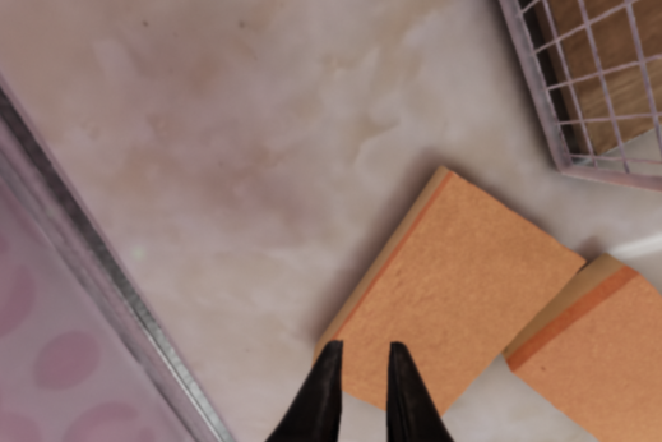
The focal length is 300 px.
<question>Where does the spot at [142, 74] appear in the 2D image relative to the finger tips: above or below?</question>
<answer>The spot at [142, 74] appears above the finger tips in the 2D image.</answer>
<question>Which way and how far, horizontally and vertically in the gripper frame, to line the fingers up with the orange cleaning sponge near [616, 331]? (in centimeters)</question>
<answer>Go 10.6 centimeters right and 1.8 centimeters down.</answer>
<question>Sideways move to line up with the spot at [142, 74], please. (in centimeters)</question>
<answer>Roughly 9.1 centimeters left.</answer>
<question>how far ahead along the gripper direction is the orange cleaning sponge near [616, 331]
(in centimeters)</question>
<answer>Approx. 3.0 centimeters.</answer>
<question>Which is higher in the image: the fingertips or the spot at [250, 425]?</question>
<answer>In the image, the fingertips appear higher than the spot at [250, 425].</answer>
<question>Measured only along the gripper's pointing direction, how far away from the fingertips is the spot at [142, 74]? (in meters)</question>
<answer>About 0.068 meters, forward only.</answer>
